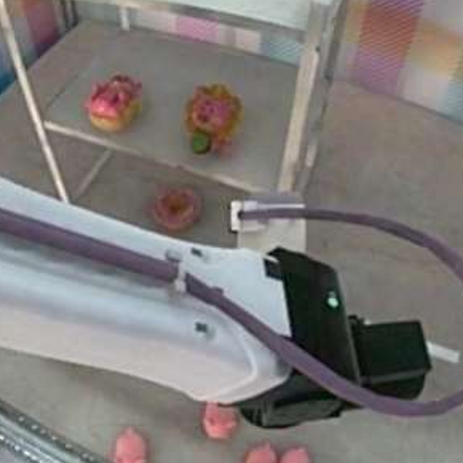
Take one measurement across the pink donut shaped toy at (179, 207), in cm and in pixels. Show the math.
Real size ~ 6.1 cm
Edge pixels: (151, 207), (199, 207)
Size in the image = 199 - 151 = 48 px
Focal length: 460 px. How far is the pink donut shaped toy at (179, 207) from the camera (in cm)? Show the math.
Distance from the camera = focal length * real size / size in the image = 460 * 6.1 / 48 = 58.5 cm
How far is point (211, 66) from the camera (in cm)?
53.8
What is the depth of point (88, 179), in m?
0.636
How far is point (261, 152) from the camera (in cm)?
45.7
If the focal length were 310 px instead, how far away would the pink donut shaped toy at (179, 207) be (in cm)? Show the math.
Distance from the camera = focal length * real size / size in the image = 310 * 6.1 / 48 = 39.4 cm
